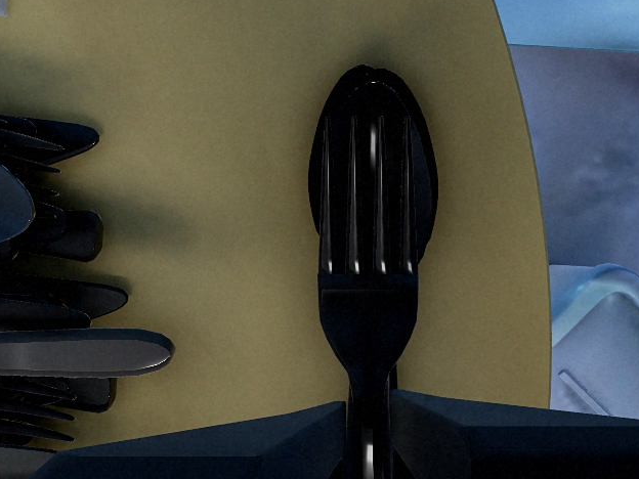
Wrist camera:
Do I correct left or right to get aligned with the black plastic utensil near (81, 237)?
Left.
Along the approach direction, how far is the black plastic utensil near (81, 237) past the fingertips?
Around 2.4 centimeters.
